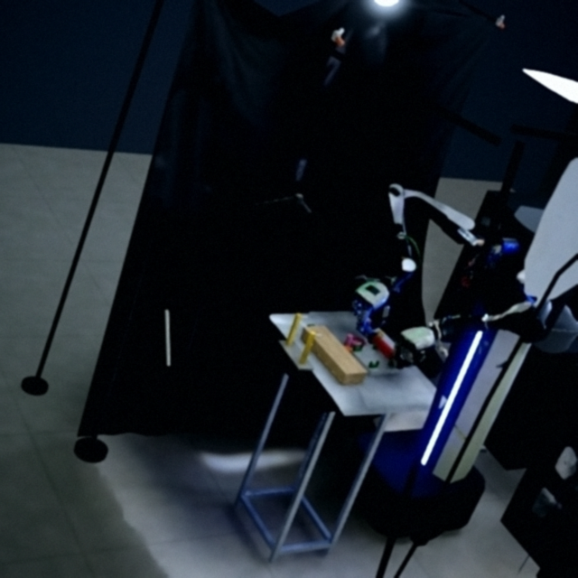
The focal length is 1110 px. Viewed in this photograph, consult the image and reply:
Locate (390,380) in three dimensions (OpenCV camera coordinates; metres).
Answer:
(0.325, 0.293, 3.551)

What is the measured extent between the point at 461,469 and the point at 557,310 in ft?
2.334

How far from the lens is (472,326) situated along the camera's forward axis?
348.7cm

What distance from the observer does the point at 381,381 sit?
3.529 metres

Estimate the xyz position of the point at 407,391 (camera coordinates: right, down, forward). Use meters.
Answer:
(0.377, 0.325, 3.526)

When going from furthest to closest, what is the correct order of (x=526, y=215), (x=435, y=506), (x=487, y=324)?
1. (x=526, y=215)
2. (x=487, y=324)
3. (x=435, y=506)

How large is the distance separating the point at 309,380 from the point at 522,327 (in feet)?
2.192

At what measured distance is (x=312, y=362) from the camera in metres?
3.500

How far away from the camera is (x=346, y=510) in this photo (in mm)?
3798

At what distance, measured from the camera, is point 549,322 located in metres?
3.803

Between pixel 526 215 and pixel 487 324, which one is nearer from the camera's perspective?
pixel 487 324

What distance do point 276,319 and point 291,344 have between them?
0.547 feet

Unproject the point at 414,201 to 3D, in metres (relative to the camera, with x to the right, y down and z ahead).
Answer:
(0.434, -0.302, 3.854)

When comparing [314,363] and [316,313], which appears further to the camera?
[316,313]

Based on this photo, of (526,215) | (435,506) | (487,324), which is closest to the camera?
(435,506)

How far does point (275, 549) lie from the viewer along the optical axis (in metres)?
3.743

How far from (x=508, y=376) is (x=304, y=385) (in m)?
0.882

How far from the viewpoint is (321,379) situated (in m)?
3.428

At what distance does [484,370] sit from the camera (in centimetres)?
387.0

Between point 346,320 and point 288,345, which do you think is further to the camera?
point 346,320

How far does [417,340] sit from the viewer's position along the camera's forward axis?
11.358 ft

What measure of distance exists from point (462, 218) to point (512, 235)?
0.623 feet

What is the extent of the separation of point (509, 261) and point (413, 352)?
51.4 centimetres
